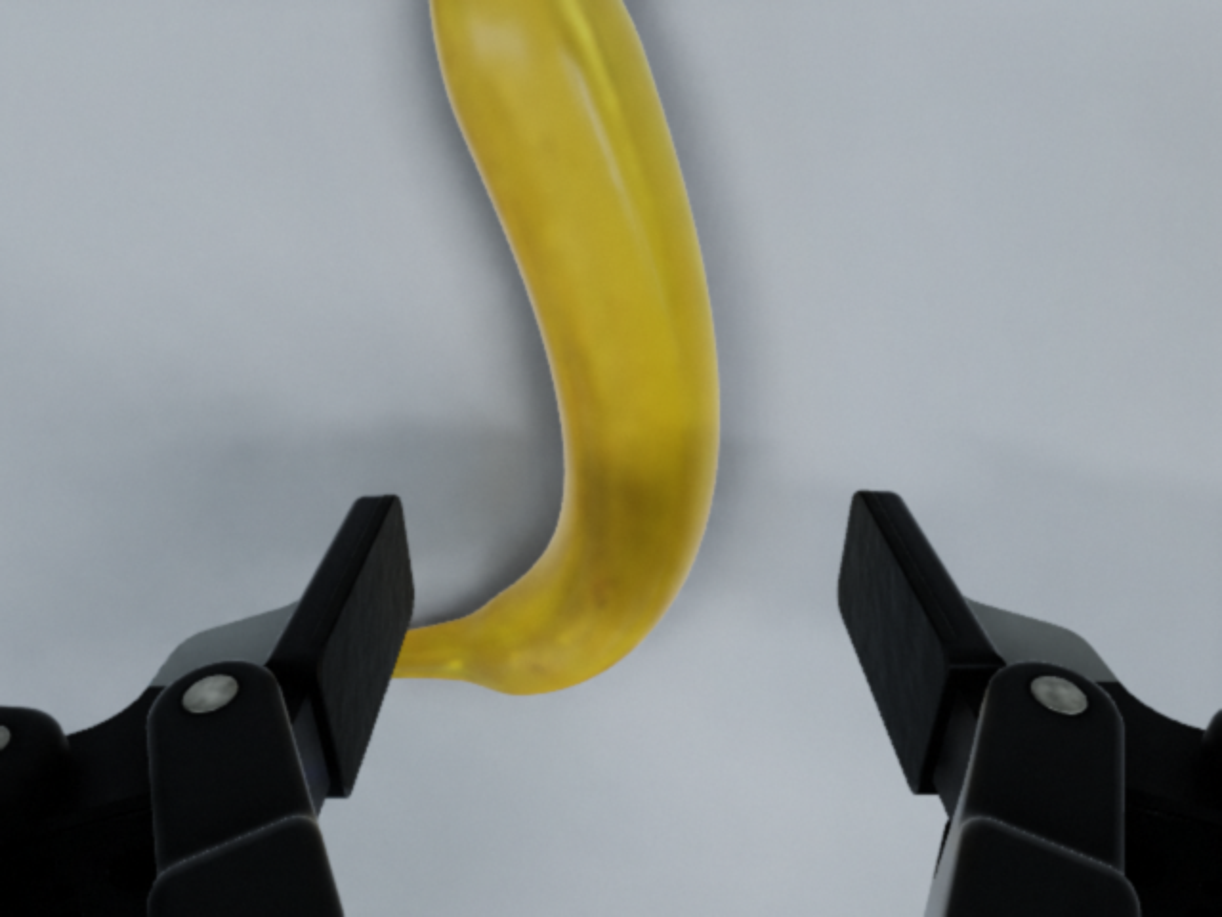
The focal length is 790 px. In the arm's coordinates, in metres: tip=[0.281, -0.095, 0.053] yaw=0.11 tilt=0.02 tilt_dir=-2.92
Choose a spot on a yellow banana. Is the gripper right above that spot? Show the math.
Yellow banana: pixel (531, 130)
Going straight down, the gripper lands at: (625, 433)
Offset right in the picture ≈ -0.016 m
Offset up in the picture ≈ 0.055 m
Picture right, in the arm's axes = (cos(yaw), sin(yaw)) = (cos(0.11), sin(0.11)) = (0.994, 0.110)
Picture up, in the arm's axes = (-sin(yaw), cos(yaw)) = (-0.110, 0.994)
Move = offset right × picture right + offset up × picture up = -0.016 × (0.994, 0.110) + 0.055 × (-0.110, 0.994) = (-0.022, 0.053) m
Target = tip + move = (0.281, -0.095) + (-0.022, 0.053) = (0.259, -0.042) m
Length of the move = √((-0.022)² + 0.053²) = 0.057 m
Lined up (within 0.02 m)? 0.057 ≥ 0.02, so no
